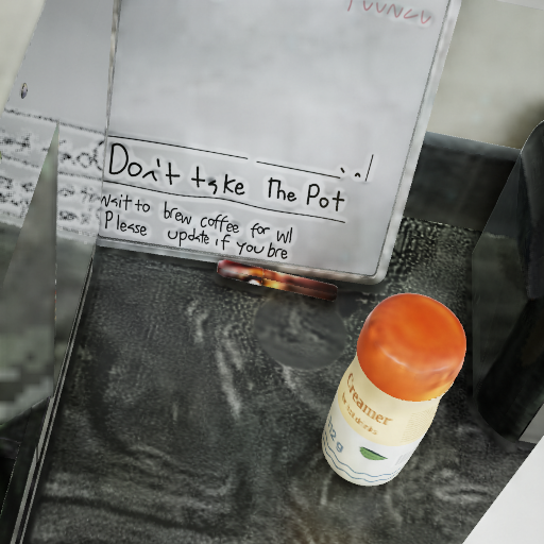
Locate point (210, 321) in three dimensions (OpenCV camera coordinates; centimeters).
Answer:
(-5.3, 4.3, 93.3)

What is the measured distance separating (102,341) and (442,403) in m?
0.296

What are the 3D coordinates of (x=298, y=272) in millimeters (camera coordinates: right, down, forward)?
(24, 0, 972)

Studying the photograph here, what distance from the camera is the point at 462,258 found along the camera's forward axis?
3.380 feet

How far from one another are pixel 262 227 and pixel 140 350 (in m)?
0.155

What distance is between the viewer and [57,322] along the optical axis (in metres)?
0.753

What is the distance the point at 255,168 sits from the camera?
36.11 inches

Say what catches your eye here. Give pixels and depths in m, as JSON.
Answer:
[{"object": "creamer bottle", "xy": [379, 441], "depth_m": 0.790}, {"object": "marker", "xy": [300, 286], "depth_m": 0.957}]

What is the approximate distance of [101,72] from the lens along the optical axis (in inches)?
29.10

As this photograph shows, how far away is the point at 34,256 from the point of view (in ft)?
2.170

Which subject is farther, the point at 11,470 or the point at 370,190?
the point at 370,190

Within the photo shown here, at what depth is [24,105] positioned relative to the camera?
0.472 metres

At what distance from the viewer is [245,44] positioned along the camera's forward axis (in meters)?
0.857

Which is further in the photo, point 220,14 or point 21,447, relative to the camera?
point 220,14

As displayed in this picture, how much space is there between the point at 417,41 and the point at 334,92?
79 millimetres

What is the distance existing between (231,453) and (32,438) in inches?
6.39

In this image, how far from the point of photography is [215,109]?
888 millimetres

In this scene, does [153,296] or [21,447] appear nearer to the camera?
[21,447]
